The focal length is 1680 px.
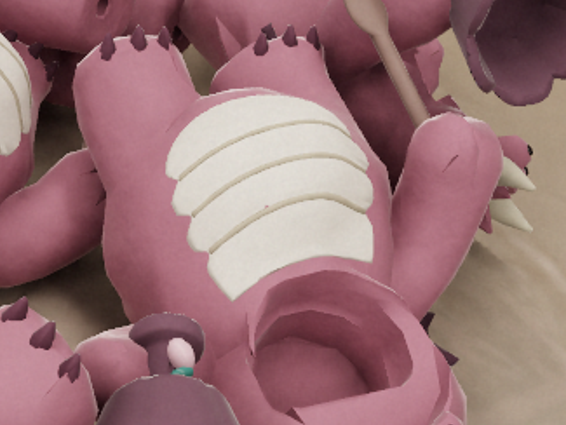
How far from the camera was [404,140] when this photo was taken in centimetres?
25.5

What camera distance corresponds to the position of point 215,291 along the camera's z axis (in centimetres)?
22.0

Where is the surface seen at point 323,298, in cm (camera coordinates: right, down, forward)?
(0.5, 1.2, 22.8)

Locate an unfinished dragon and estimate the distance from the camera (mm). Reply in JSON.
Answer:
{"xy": [288, 265], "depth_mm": 222}

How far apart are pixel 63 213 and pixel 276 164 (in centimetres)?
3.9

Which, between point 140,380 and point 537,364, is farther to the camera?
point 537,364

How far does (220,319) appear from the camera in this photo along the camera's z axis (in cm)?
22.0

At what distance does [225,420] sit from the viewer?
0.187m

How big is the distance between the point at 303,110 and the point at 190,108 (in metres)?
0.016

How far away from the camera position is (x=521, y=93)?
239 millimetres

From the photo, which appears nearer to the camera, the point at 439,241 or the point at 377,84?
the point at 439,241

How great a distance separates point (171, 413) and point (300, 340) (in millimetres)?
53

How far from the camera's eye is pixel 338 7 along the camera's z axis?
25.2 centimetres

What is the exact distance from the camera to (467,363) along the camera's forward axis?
0.259 meters

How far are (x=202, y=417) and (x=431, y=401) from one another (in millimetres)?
46

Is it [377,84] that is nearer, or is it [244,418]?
[244,418]

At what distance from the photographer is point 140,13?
0.929 feet

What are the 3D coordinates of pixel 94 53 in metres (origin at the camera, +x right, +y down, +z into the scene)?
(-0.026, -0.022, 0.233)
